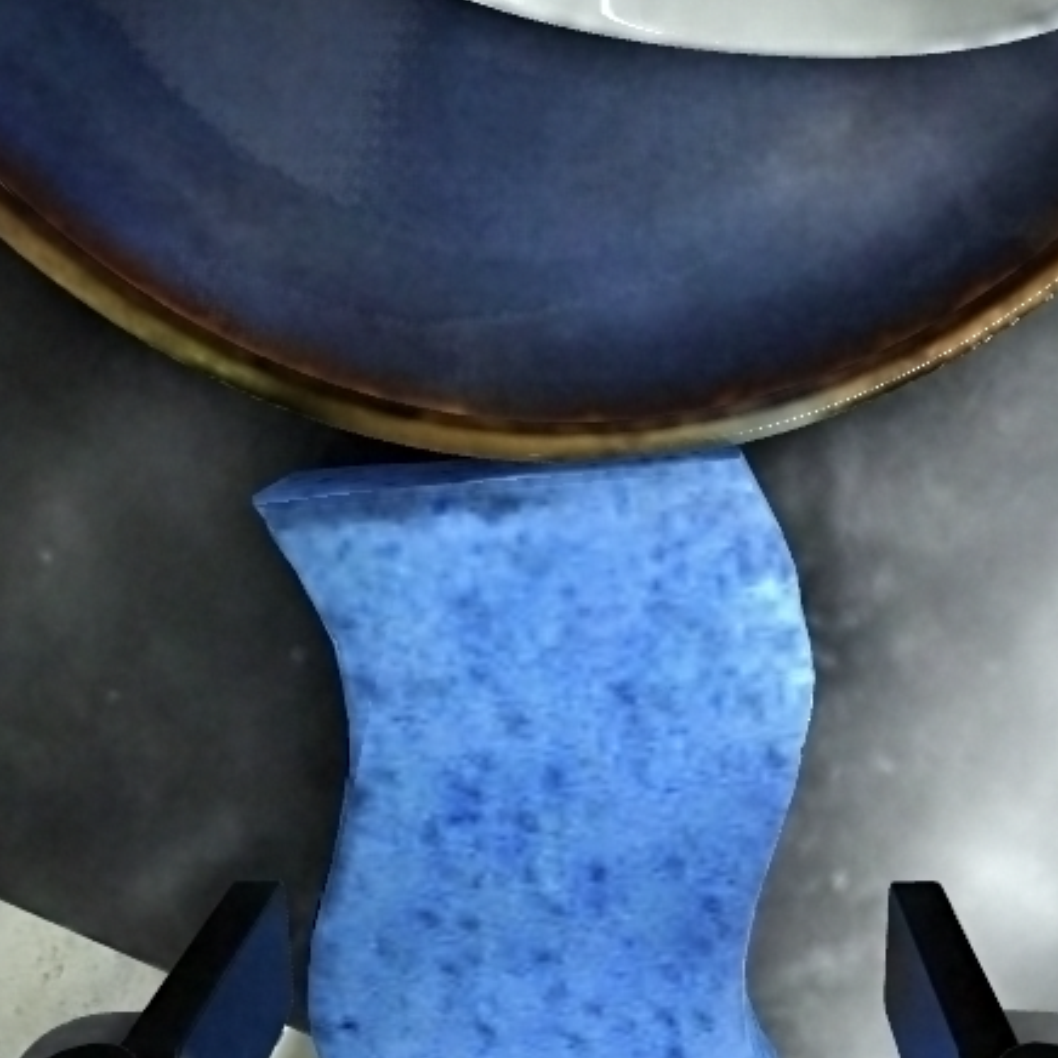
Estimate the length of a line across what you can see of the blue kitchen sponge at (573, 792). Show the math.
Real size ≈ 6.7 cm
Endpoints: (342, 803), (795, 782)
Apparent size = √((795 - 342)² + (803 - 782)²) = 453 px
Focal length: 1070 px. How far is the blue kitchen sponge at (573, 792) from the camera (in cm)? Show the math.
Depth = focal length · real size / apparent size = 1070 · 6.7 / 453 = 15.8 cm
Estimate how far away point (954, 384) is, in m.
0.171
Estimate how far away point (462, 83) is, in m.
0.153
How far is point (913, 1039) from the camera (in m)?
0.139
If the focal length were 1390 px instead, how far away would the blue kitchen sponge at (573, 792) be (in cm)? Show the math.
Depth = focal length · real size / apparent size = 1390 · 6.7 / 453 = 20.6 cm
